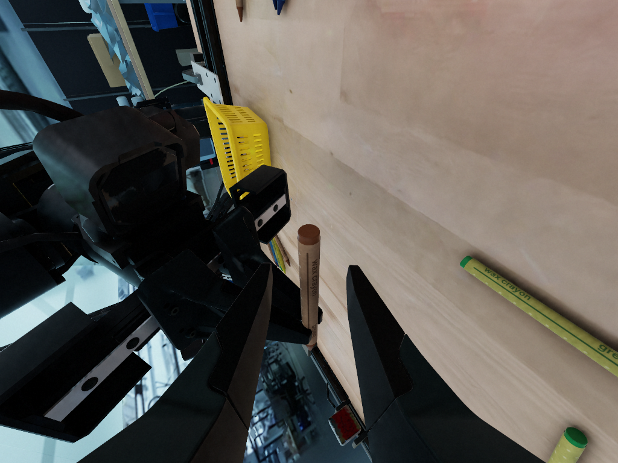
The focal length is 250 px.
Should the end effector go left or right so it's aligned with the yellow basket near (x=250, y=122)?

Left.

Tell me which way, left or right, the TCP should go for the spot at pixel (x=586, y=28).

Right.

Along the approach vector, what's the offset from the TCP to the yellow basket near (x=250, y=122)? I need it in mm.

273 millimeters.

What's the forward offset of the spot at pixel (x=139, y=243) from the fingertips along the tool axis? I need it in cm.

2.7 centimeters.

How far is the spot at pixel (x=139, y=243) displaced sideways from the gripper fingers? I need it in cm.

8.9 centimeters left.

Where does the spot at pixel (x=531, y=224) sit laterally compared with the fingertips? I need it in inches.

4.0 inches right.

